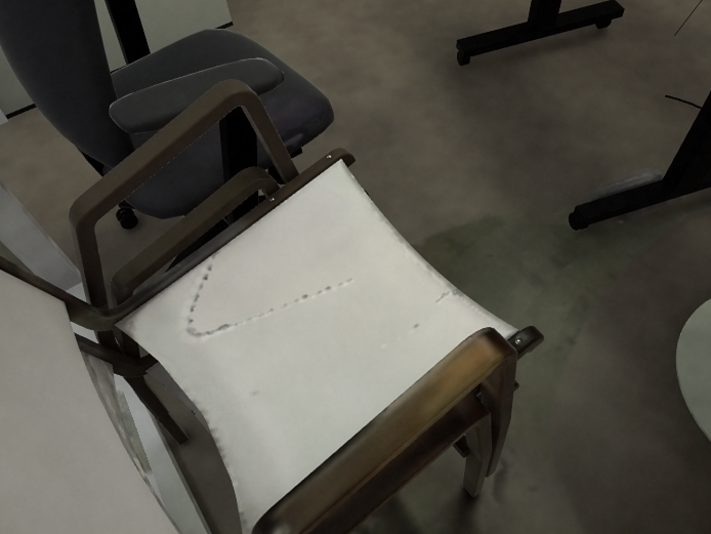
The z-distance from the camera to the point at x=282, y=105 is 1.17 m.
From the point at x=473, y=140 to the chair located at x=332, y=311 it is 1.13 m.
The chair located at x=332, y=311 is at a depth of 0.84 m.
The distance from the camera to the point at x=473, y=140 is 1.79 m.
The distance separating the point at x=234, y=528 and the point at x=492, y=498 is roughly 0.55 m.
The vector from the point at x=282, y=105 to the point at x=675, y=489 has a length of 1.15 m.
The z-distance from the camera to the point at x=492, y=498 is 1.19 m.
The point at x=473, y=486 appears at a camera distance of 1.10 m.
